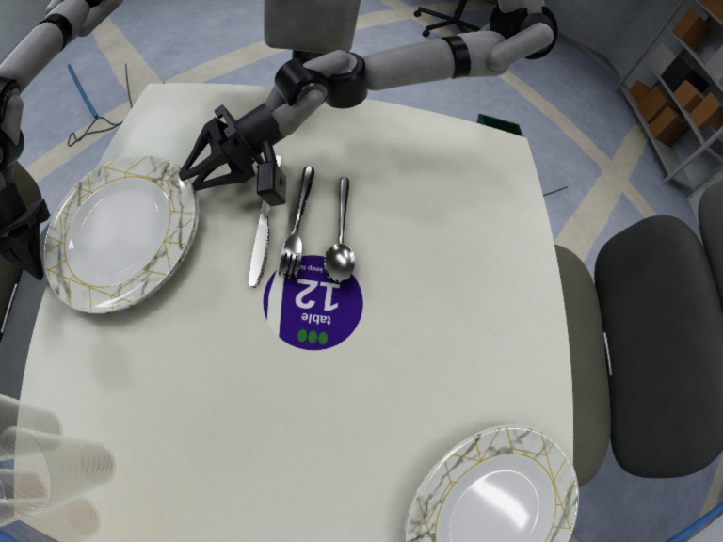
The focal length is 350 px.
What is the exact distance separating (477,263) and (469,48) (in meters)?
0.307

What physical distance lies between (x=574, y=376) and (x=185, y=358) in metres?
0.811

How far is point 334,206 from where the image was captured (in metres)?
0.492

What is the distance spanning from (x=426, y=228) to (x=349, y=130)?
0.218 metres

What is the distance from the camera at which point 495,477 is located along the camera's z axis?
0.361m

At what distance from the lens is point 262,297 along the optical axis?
1.381 ft

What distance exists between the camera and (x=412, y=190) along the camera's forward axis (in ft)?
1.730

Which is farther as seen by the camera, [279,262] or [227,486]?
[279,262]

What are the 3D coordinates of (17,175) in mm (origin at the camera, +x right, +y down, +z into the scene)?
(-837, -233, 531)

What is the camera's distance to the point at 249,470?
0.336m

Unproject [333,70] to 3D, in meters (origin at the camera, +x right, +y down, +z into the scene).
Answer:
(-0.034, -0.245, 0.377)

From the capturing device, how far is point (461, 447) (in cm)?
35.8

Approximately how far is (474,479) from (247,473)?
10.58 inches

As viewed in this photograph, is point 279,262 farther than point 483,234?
No

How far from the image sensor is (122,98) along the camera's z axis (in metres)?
1.462

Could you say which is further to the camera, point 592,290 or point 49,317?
point 592,290

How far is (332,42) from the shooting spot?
0.538 meters
